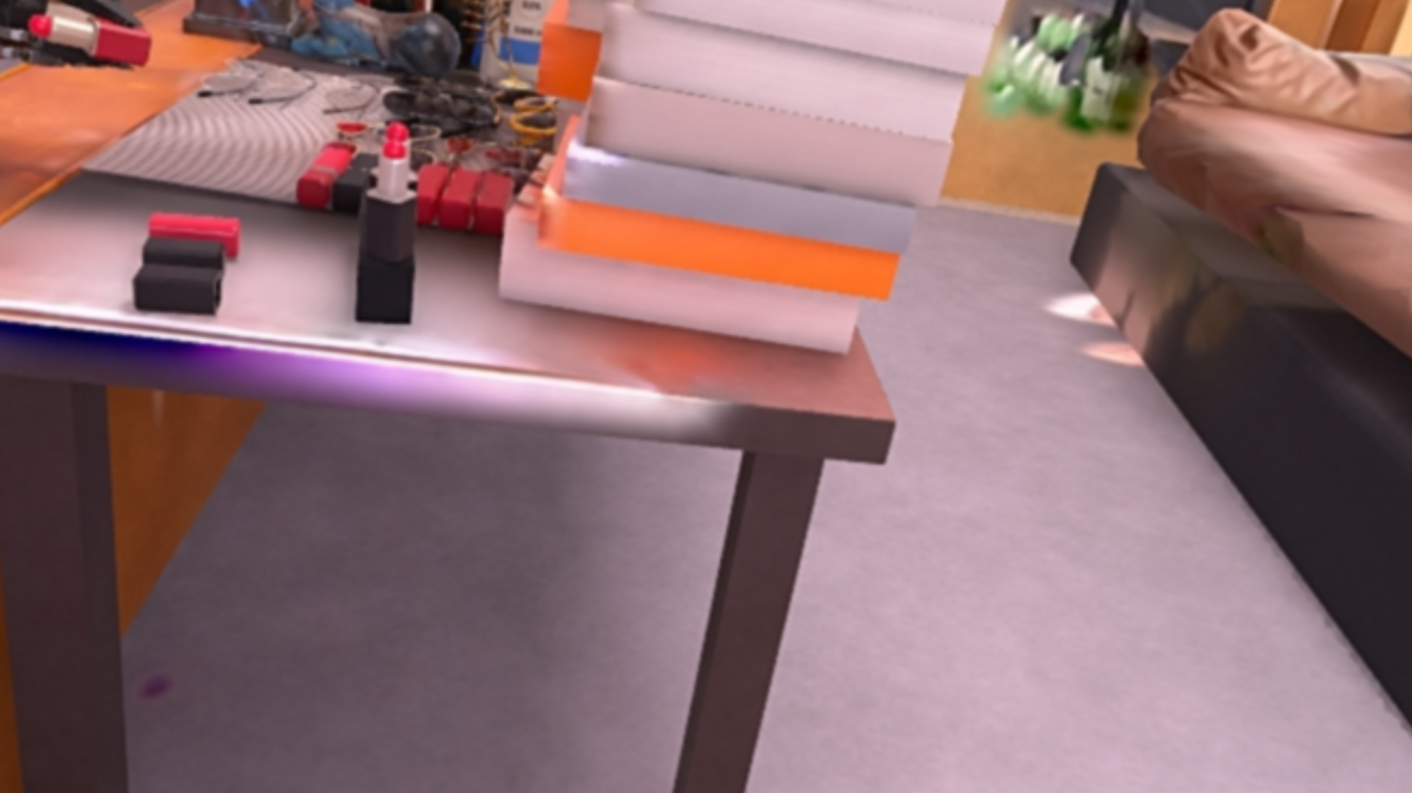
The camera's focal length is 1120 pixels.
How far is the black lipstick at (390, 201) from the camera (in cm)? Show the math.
Real size ≈ 6.7 cm
Opposite edges: (388, 261), (394, 140)
Size in the image = √((394 - 388)² + (261 - 140)²) = 121 px
Distance = focal length × real size / size in the image = 1120 × 6.7 / 121 = 62.0 cm
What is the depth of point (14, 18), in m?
0.69
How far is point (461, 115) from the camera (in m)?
0.98
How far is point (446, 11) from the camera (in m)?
1.18
